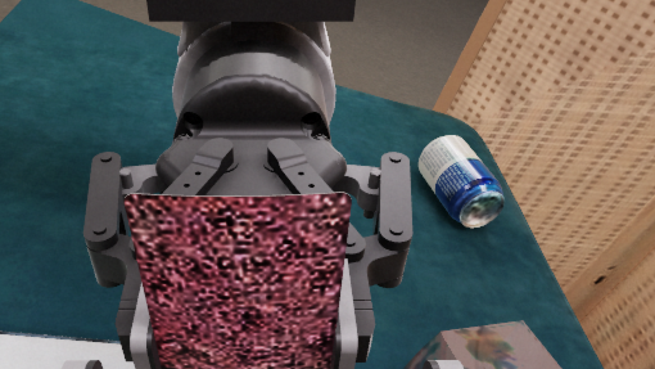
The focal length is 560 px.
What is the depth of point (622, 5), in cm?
92.2
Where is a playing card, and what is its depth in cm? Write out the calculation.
Pixel: (272, 253)
Edges: (145, 295), (340, 294)
Span in pixels = √((340 − 145)² + (295 − 294)²) = 195 px
Real span ≈ 5.7 cm
Distance from the camera = focal length × real span / span in pixels = 560 × 5.7 / 195 = 16.4 cm
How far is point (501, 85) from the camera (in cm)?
111.3
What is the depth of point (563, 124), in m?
1.04
